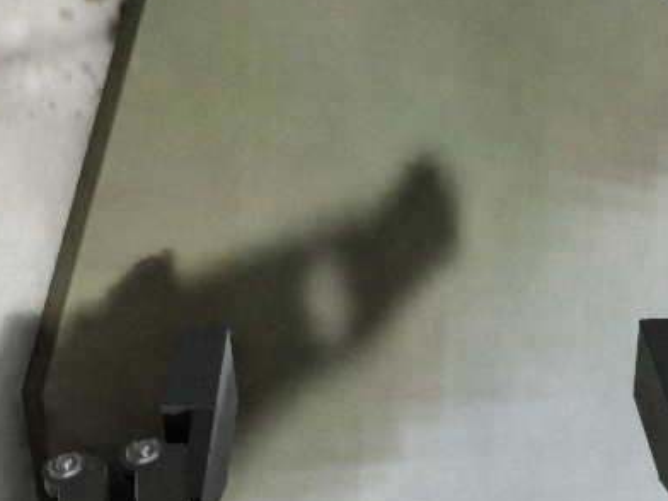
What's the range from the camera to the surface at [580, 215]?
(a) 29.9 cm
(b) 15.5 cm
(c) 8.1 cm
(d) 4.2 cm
a
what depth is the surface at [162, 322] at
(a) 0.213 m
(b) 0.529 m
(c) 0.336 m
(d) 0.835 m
a
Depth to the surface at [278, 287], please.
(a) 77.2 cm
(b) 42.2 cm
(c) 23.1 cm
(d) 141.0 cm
c
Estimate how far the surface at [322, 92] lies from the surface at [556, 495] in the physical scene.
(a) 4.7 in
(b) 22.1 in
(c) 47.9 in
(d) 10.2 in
a
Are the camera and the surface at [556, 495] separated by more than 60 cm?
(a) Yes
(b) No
b
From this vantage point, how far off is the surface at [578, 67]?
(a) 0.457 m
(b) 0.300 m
b
